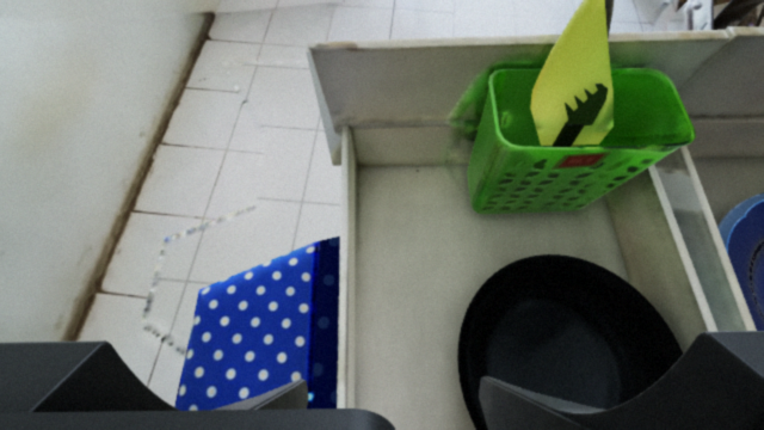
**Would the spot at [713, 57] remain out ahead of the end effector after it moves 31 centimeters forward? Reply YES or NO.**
NO

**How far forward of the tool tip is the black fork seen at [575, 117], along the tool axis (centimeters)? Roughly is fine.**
About 23 centimeters.

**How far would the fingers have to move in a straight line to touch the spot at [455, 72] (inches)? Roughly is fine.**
Looks like 11 inches.

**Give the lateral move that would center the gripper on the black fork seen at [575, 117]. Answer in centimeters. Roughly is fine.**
Should be 18 centimeters right.

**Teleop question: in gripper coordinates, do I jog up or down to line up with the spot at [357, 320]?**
Move the gripper down.

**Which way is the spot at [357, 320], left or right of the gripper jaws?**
The spot at [357, 320]? left.

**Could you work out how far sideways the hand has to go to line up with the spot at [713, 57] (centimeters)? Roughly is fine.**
About 30 centimeters right.

